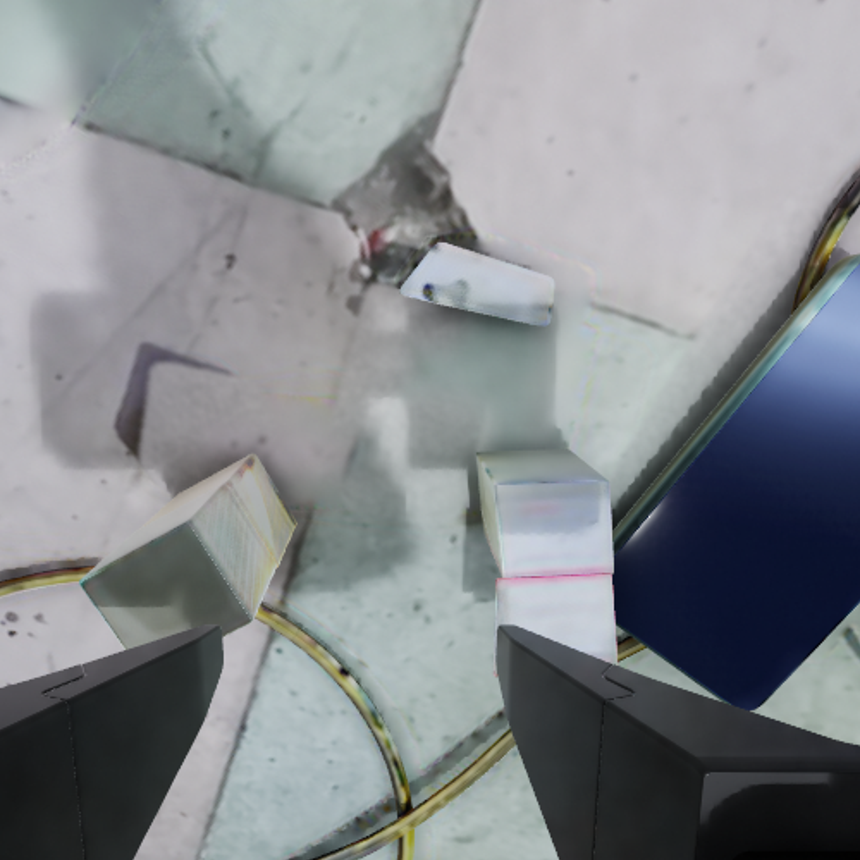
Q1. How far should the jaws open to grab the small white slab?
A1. 2 cm

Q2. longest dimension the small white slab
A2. 5 cm

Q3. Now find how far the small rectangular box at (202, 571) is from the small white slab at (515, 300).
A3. 13 cm

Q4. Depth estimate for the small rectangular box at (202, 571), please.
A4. 16 cm

